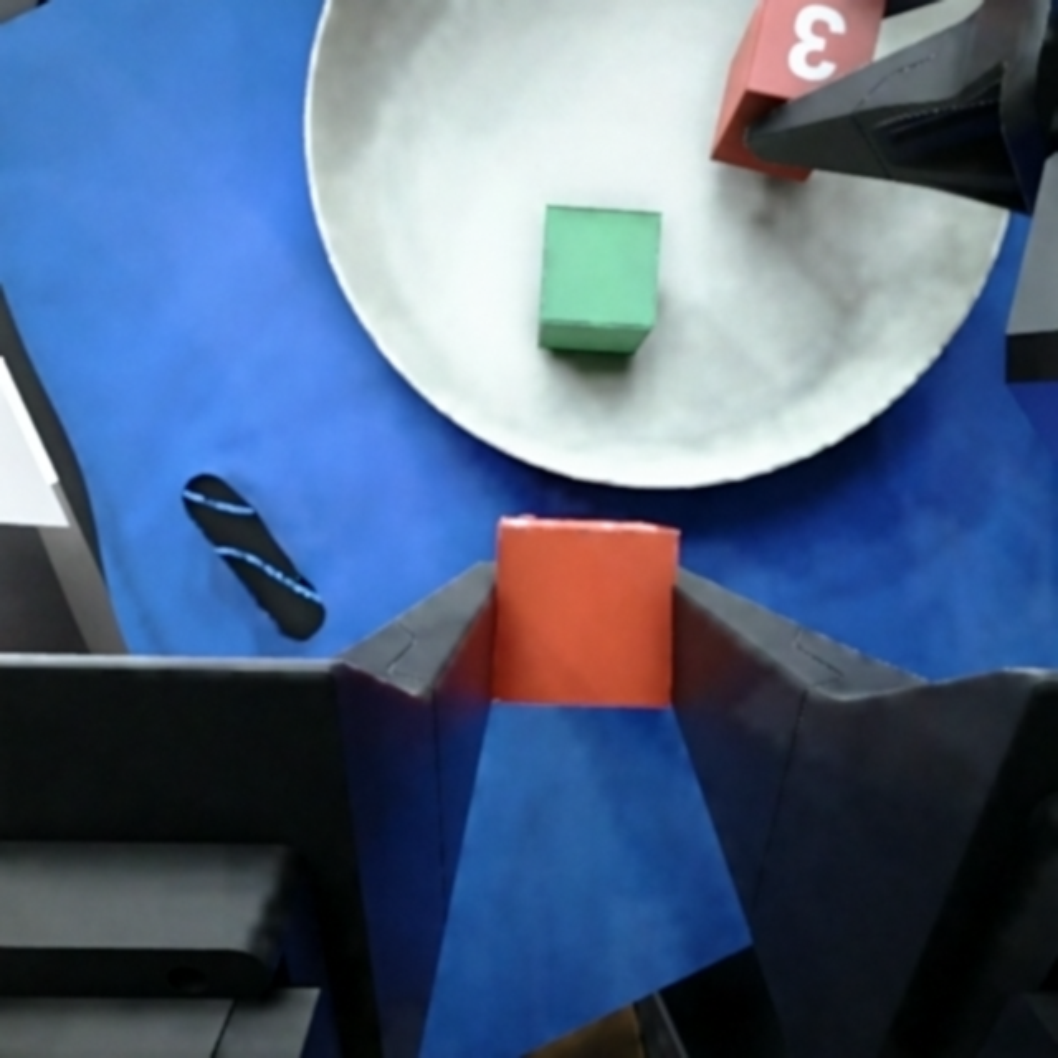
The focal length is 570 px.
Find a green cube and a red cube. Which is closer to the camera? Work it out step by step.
Green cube: at (602, 291), depth ≈ 15.5 cm
Red cube: at (559, 582), depth ≈ 9.4 cm
Comparison: 9.4 < 15.5
Closer: red cube
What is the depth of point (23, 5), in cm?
18.4
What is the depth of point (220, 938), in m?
0.034
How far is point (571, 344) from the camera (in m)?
0.177
